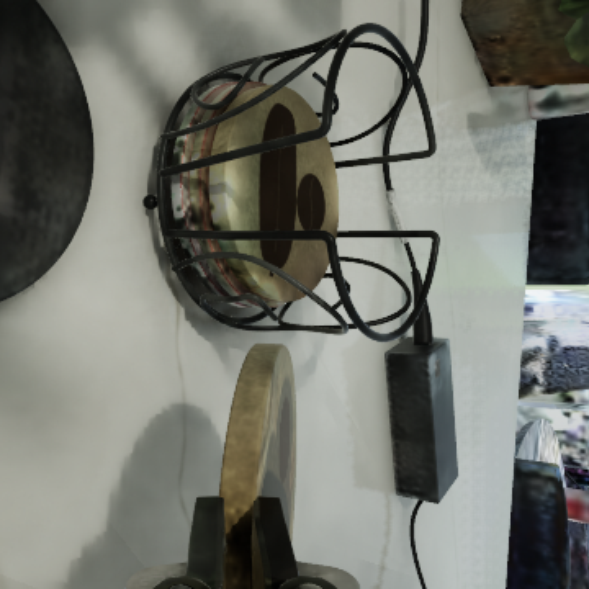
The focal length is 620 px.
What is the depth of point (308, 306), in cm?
35.6
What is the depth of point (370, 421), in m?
0.424
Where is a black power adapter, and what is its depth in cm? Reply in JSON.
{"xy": [434, 421], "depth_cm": 42.9}
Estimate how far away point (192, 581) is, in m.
0.111
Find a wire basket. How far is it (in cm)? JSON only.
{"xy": [329, 89], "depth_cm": 20.3}
